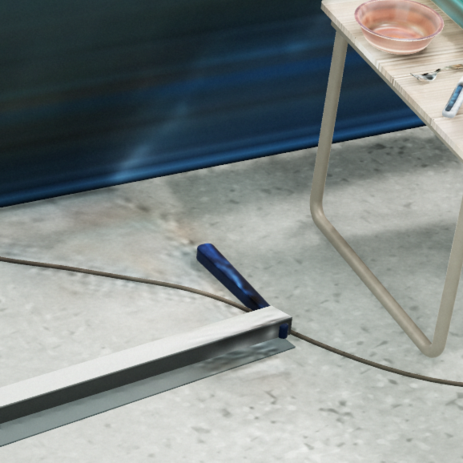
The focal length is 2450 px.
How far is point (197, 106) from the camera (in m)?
4.725
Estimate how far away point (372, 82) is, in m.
4.925
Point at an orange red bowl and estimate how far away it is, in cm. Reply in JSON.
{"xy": [408, 33], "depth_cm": 441.9}
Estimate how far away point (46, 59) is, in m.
4.488
